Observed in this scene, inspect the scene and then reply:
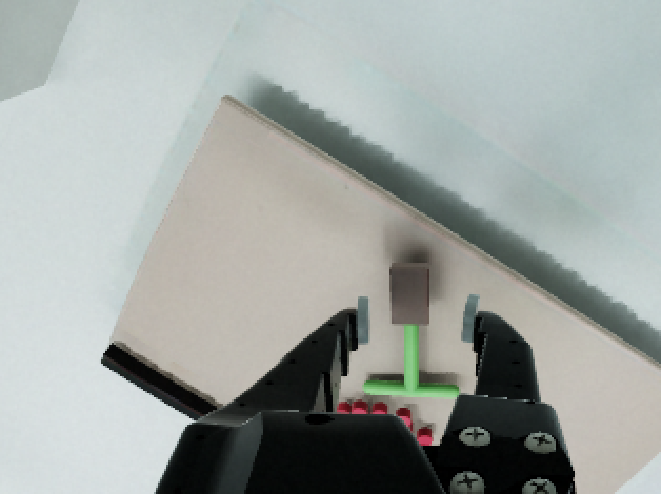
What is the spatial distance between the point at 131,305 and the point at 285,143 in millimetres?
84

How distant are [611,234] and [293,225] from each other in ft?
0.357

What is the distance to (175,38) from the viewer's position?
6.89 inches

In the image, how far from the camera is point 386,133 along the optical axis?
180 millimetres

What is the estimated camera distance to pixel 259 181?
0.571ft

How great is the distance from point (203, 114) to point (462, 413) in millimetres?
135

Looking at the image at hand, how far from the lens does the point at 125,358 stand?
207 mm

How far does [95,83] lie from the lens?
0.606ft

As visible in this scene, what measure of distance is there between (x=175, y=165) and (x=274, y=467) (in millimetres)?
138

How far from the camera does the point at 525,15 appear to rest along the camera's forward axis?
0.158m

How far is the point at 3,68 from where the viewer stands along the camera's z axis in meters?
0.152

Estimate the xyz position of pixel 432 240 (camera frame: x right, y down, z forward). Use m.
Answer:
(0.031, -0.002, 0.175)

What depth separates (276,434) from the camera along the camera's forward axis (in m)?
0.083

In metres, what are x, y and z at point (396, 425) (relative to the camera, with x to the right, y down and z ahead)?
(0.010, 0.028, 0.085)

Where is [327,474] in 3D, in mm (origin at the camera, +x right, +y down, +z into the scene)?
(-1, 31, 75)

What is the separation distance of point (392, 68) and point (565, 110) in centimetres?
5.6

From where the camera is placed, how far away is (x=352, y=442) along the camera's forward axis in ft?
0.265
